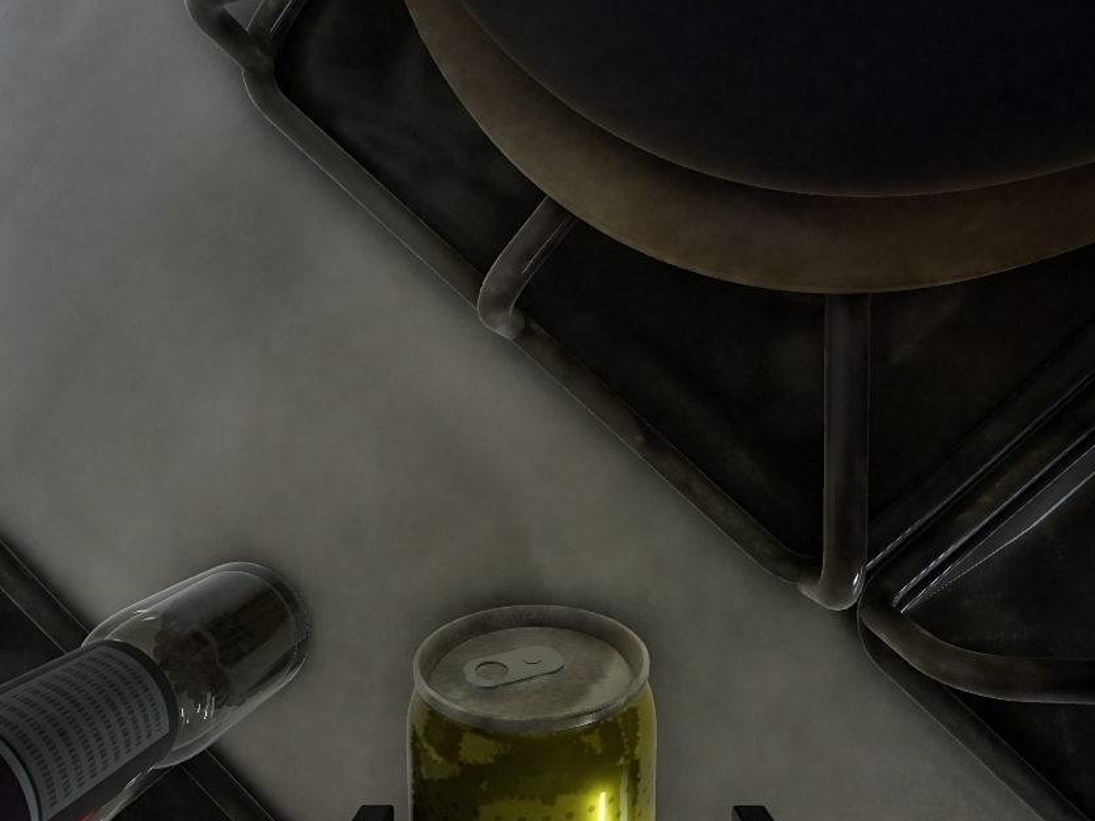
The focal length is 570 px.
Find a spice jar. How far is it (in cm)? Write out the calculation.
Pixel: (199, 633)
Edge pixels: (99, 623), (182, 762)
Span in pixels = sqrt((182 - 99)^2 + (762 - 623)^2) = 162 px
Real span: about 3.9 cm
Depth = focal length * real span / span in pixels = 570 * 3.9 / 162 = 13.7 cm
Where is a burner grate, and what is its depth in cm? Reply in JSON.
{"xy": [886, 636], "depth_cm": 13.3}
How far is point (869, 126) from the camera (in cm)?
5.6
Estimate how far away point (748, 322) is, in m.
0.157
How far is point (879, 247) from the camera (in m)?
0.096
